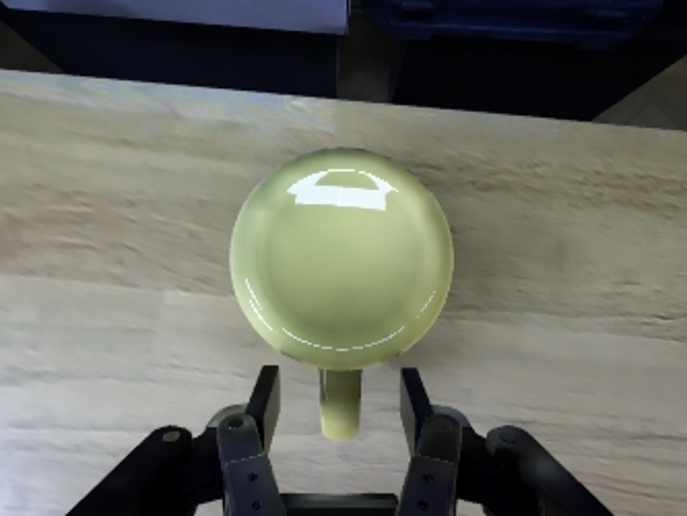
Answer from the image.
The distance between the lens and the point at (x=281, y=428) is 23.6cm.
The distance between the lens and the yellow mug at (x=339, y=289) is 15.7cm.
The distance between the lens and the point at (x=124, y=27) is 66.4cm.
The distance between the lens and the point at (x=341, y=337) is 15.4cm.
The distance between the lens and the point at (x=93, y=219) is 24.3cm.
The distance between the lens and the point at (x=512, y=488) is 13.0cm.
